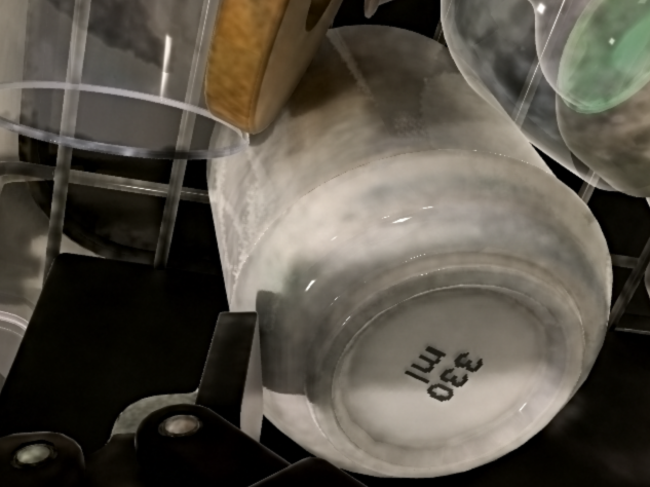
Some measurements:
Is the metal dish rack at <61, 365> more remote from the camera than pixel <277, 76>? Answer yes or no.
Yes
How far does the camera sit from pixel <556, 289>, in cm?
Its depth is about 15.5 cm.
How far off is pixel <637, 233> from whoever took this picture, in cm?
It's 33.8 cm away.
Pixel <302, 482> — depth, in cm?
I'd say 9.3 cm.
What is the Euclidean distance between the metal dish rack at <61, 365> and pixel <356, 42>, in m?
0.105 m
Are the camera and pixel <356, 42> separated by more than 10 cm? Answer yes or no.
Yes
